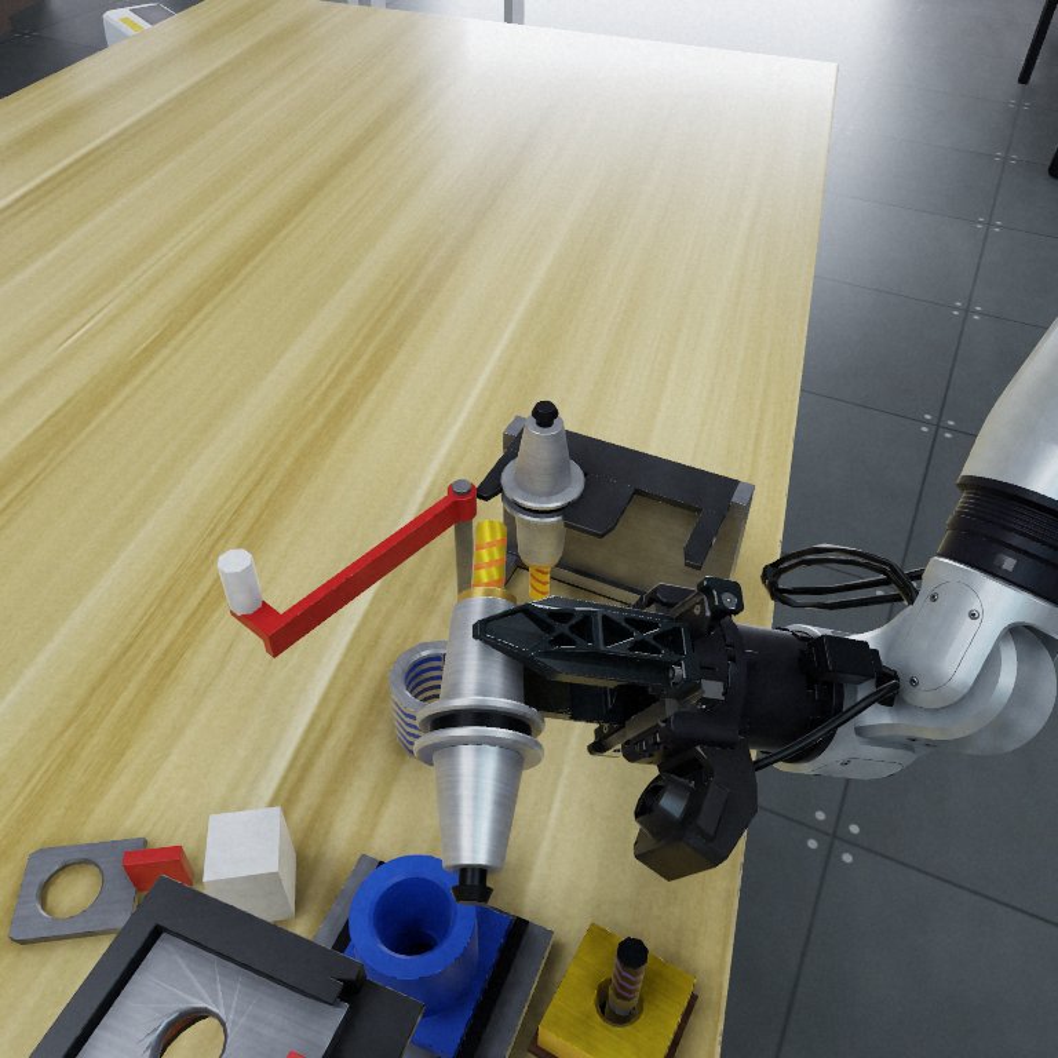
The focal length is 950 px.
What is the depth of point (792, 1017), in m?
1.106
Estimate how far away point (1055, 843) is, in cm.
127.0
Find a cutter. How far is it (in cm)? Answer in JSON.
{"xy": [486, 537], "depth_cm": 35.6}
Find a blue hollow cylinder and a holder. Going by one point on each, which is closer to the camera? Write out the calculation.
Blue hollow cylinder: pixel (429, 973), depth ≈ 35.8 cm
Holder: pixel (469, 777), depth ≈ 30.3 cm
Compare the depths: 30.3 < 35.8
Closer to the camera: holder
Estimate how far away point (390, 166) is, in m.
1.031
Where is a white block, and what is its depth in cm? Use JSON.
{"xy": [237, 874], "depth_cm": 40.1}
